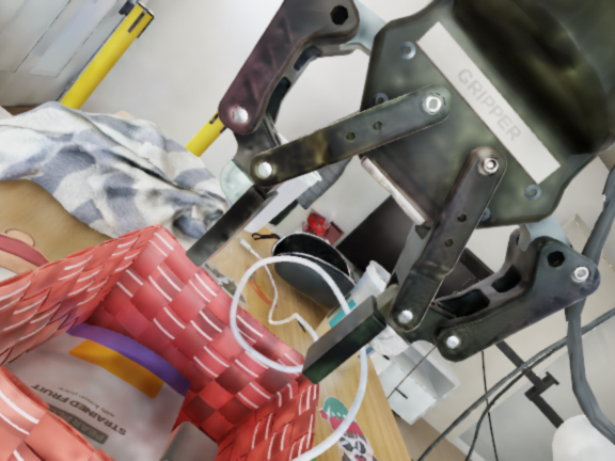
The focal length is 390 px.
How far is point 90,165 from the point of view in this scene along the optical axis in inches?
13.29

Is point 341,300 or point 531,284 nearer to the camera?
point 531,284

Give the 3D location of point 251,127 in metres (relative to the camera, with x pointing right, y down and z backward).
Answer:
(-0.018, -0.034, -0.131)

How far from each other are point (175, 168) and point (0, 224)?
177 mm

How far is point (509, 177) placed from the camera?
124mm

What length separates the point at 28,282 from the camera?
141 mm

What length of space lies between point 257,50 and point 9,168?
0.880 feet

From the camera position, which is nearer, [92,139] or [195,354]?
[195,354]

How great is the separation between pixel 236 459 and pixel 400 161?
18.4 centimetres

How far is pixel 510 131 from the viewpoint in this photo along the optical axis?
120mm

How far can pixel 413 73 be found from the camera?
123 millimetres

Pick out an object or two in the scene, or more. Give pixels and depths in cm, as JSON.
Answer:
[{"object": "white charging cable", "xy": [245, 346], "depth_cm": 22.3}]

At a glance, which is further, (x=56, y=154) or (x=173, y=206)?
(x=173, y=206)

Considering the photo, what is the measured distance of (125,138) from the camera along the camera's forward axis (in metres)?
0.36

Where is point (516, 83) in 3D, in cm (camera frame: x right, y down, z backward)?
(6.4, -4.5, -11.7)

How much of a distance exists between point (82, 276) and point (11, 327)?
0.117 feet

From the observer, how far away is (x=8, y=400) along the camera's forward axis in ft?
0.36

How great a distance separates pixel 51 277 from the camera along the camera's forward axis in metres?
0.15
